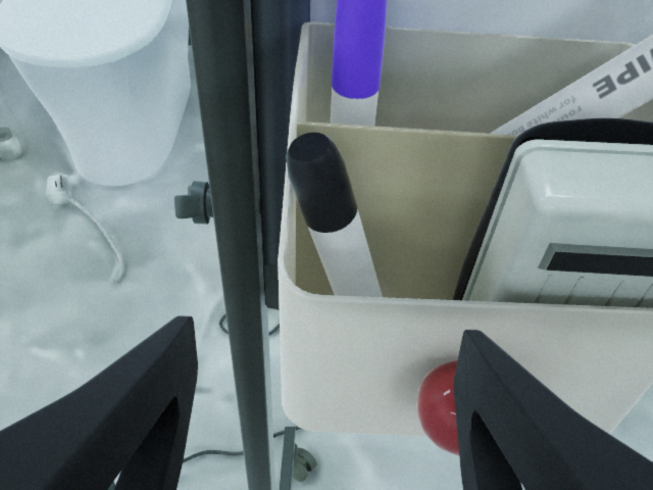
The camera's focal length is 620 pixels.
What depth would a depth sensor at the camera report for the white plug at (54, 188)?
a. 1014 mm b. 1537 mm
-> b.
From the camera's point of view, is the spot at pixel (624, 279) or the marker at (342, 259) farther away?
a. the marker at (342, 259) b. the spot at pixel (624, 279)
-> a.
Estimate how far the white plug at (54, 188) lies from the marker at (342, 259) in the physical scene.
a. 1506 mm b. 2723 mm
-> a.
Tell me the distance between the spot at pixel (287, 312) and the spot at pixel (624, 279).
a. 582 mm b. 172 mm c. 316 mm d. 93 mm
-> d.
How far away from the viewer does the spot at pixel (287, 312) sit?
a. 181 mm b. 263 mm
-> a.
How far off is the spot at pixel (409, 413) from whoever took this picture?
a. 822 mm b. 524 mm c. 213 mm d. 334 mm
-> c.
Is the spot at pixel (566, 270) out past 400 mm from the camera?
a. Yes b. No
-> b.
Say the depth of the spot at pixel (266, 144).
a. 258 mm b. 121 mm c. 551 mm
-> a.
